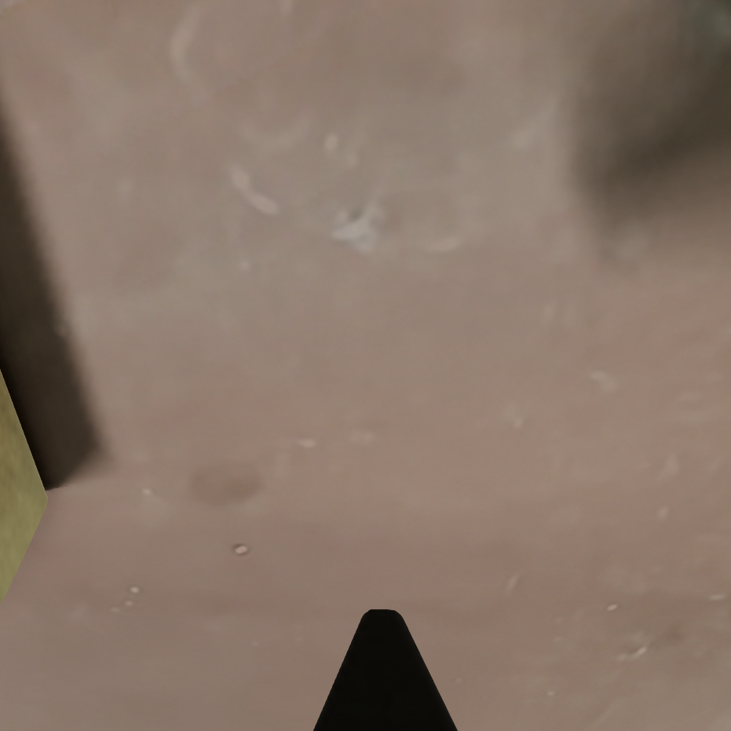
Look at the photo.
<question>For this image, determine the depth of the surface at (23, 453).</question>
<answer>18.4 centimetres</answer>
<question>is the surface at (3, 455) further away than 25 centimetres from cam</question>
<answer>No</answer>
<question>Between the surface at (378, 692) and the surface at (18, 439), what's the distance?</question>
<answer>13.1 centimetres</answer>
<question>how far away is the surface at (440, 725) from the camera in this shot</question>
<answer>7.5 centimetres</answer>
